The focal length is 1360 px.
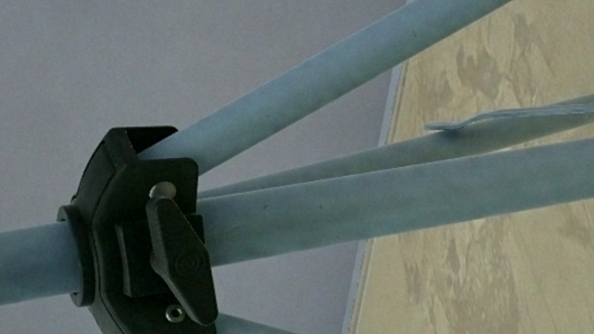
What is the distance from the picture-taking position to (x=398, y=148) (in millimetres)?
471

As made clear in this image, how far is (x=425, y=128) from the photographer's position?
0.50 m

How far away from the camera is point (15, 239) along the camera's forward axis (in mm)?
348

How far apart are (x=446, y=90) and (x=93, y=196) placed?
0.47 m

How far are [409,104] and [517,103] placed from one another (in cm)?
13.1

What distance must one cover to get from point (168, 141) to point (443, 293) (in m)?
0.51

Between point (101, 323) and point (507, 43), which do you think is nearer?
point (101, 323)

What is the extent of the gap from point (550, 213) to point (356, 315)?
0.965 feet

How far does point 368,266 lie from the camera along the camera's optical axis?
94.1 cm

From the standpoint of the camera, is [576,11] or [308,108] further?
[576,11]

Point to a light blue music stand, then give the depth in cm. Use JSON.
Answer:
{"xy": [140, 231], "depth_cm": 34.3}

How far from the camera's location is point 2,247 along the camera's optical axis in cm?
34.5

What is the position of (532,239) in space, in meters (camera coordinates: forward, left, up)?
(0.726, -0.127, -0.039)

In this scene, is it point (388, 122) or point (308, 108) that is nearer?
point (308, 108)

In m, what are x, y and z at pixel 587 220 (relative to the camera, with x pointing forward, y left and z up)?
(0.673, -0.145, -0.026)

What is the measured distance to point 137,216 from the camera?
1.140ft

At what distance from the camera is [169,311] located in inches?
13.76

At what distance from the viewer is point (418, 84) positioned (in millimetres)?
827
